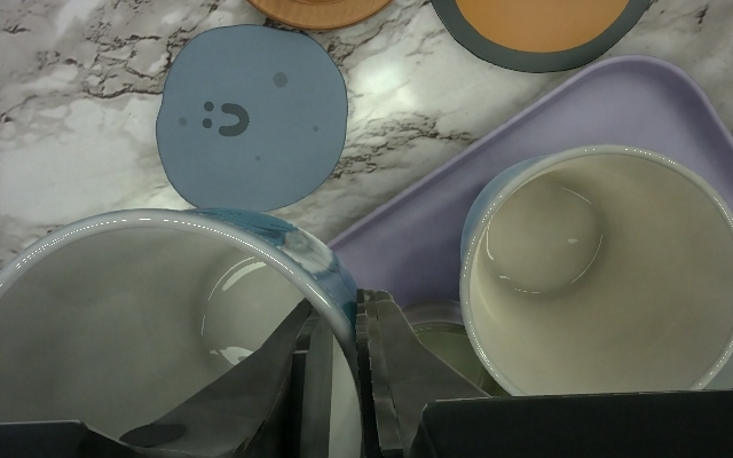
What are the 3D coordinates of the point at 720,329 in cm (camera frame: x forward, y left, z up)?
(19.9, -10.5, -3.0)

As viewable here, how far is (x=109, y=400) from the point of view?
6.88 inches

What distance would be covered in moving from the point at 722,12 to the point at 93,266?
26.7 cm

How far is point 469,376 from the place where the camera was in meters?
0.303

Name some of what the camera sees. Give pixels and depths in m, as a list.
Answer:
- blue coaster (274,152): 0.301 m

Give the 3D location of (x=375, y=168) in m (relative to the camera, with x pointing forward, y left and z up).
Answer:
(0.302, -0.004, 0.027)

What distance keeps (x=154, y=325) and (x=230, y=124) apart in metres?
0.127

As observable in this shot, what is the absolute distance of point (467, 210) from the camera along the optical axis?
0.299 meters

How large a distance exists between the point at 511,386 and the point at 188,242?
0.338 ft

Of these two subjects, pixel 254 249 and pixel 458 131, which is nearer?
pixel 254 249

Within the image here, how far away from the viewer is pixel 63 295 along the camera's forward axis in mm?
148

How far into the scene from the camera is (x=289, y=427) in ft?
0.316

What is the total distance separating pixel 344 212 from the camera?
305 millimetres

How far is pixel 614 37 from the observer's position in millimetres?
284

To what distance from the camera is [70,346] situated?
161mm

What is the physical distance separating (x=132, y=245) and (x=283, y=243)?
0.134 feet

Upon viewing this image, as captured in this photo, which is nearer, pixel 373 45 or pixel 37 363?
pixel 37 363

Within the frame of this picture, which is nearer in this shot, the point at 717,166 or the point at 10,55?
the point at 717,166
